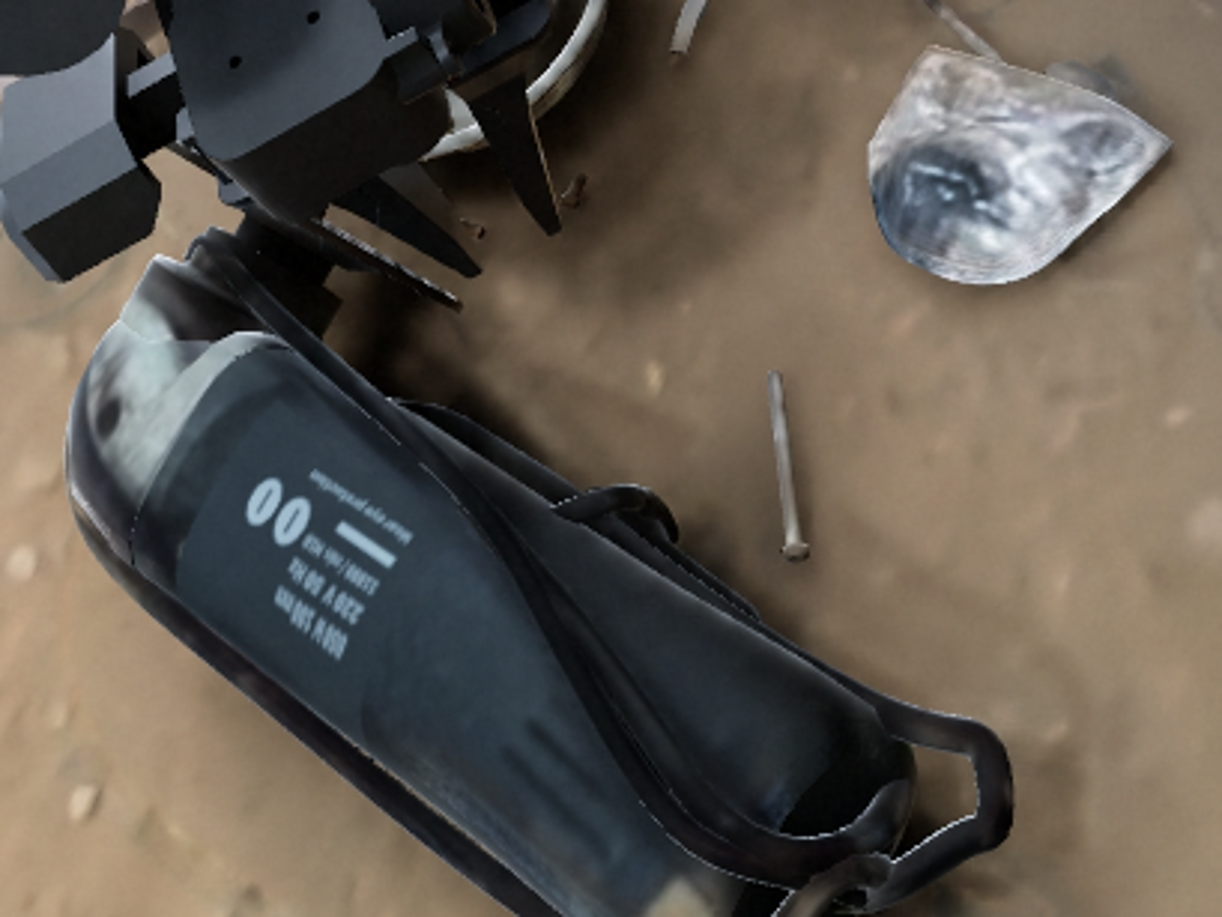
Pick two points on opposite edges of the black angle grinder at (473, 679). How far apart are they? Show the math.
Physical size ≈ 9.7 cm
Edge pixels: (373, 803), (631, 484)
Size in pixels = √((631 - 373)² + (803 - 484)²) = 410 px
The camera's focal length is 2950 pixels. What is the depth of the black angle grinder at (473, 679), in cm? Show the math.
Distance from the camera = focal length × physical size / size in pixels = 2950 × 9.7 / 410 = 69.8 cm
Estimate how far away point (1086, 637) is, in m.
0.660
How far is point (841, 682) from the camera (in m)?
0.645
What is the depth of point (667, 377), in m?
0.767
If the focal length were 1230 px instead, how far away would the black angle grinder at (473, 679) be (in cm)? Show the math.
Distance from the camera = focal length × physical size / size in pixels = 1230 × 9.7 / 410 = 29.1 cm
